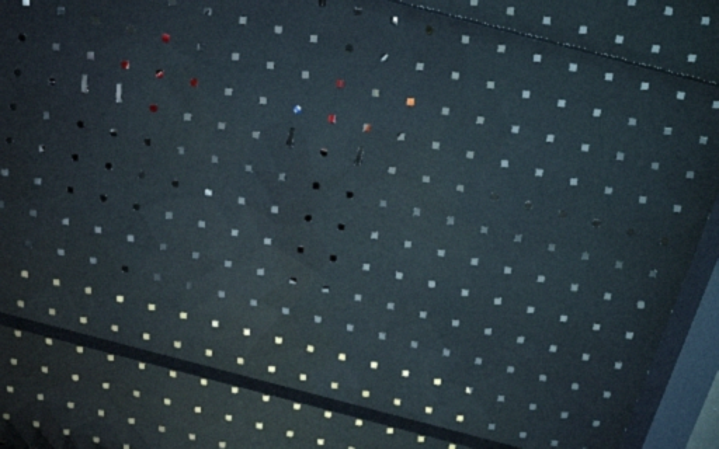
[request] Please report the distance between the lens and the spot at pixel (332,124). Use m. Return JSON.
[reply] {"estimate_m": 0.565}
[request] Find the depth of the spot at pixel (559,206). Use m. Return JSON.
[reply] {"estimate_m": 0.569}
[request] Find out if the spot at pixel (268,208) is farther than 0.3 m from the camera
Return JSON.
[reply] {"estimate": true}
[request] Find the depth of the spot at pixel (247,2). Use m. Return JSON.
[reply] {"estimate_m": 0.546}
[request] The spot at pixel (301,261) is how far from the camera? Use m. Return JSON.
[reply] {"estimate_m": 0.594}
